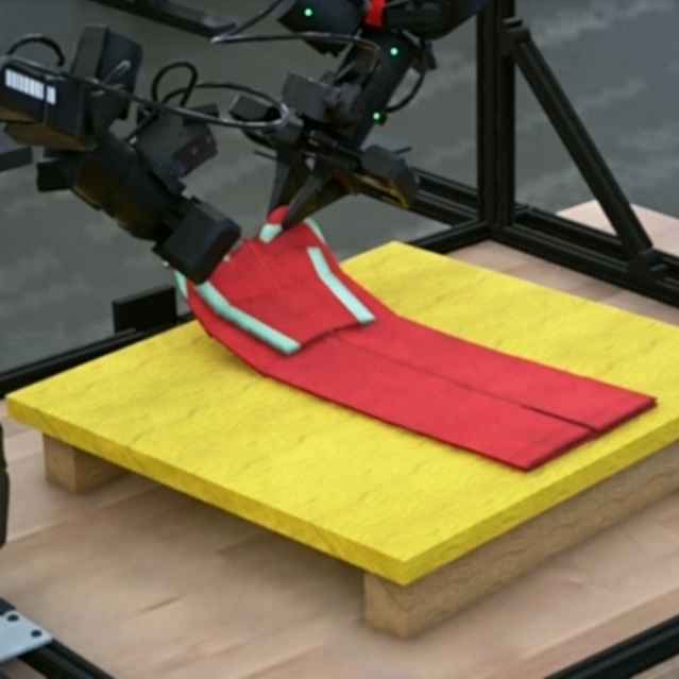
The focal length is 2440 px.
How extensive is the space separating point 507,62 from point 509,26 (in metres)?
0.048

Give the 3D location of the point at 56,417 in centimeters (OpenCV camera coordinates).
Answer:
(-23.3, 6.4, 201.5)

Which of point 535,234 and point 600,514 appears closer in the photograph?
point 600,514

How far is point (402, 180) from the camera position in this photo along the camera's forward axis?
216.5cm

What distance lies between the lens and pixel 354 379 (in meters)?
2.044

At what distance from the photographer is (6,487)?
1810 mm

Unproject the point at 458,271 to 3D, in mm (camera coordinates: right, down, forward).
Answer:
(112, -64, 2297)

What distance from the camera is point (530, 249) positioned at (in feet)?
8.399

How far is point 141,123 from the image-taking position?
6.748 ft

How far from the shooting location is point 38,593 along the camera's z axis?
1.907m

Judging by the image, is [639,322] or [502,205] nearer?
[639,322]

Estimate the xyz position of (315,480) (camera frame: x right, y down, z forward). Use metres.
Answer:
(-0.019, 0.109, 1.891)

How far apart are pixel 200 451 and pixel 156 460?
3.6 centimetres

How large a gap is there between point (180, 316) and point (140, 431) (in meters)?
0.409

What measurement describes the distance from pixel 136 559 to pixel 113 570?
2.4 centimetres

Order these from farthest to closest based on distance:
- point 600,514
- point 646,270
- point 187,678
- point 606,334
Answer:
1. point 646,270
2. point 606,334
3. point 600,514
4. point 187,678

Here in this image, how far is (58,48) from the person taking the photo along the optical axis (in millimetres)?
1994

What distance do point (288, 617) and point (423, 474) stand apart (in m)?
0.154

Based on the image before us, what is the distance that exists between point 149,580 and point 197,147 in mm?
375

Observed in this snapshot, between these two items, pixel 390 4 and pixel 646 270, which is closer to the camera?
pixel 390 4

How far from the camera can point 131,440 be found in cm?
196.8

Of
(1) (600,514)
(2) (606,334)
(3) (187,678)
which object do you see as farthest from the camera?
(2) (606,334)

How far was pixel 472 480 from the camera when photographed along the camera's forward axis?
6.177ft
